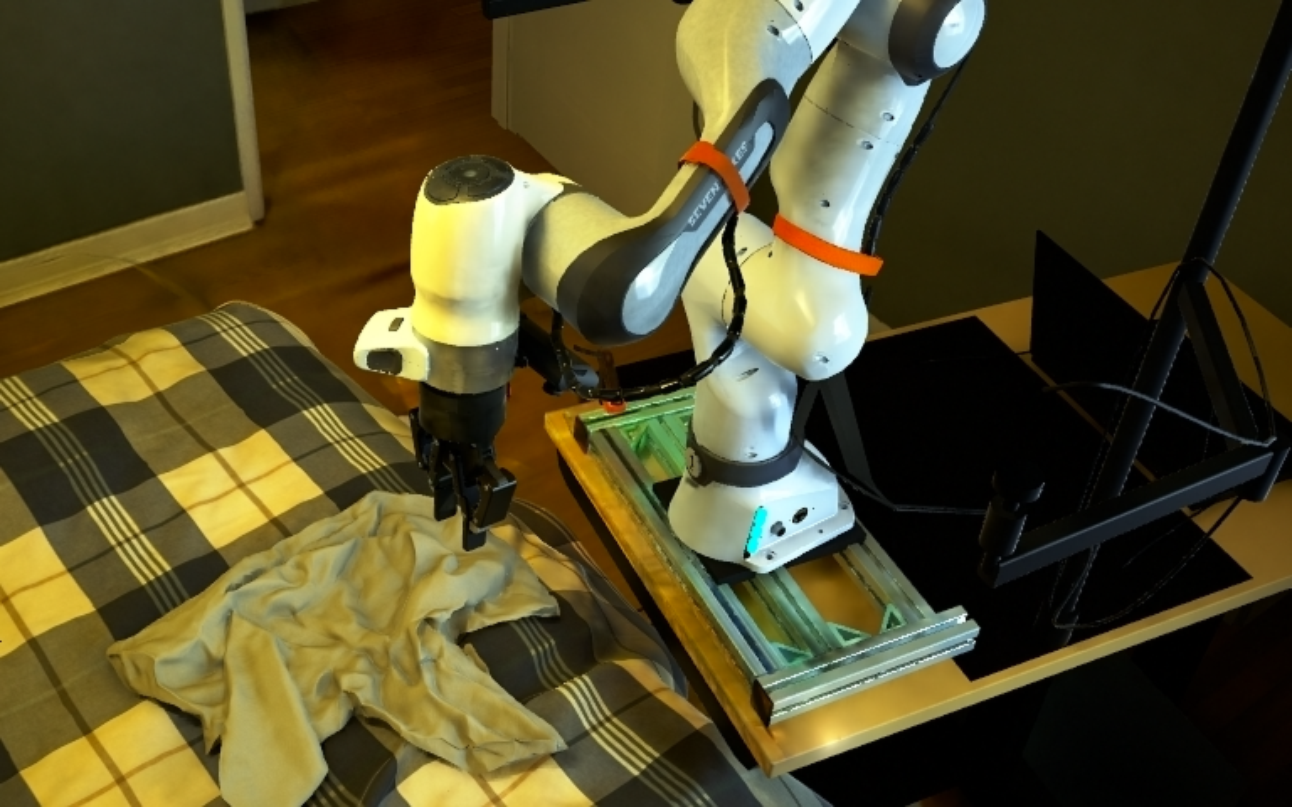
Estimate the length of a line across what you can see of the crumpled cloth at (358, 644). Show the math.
Actual size ≈ 49.6 cm
Endpoints: (126, 686), (559, 608)
Size in the image = √((559 - 126)² + (686 - 608)²) = 440 px
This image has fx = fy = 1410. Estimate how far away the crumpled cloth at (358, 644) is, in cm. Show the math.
Depth = focal length · actual size / size in the image = 1410 · 49.6 / 440 = 158.9 cm
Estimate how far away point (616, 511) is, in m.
1.739
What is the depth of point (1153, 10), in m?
2.366
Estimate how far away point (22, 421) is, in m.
1.874
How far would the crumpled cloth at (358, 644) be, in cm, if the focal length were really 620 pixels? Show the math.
Depth = focal length · actual size / size in the image = 620 · 49.6 / 440 = 69.9 cm
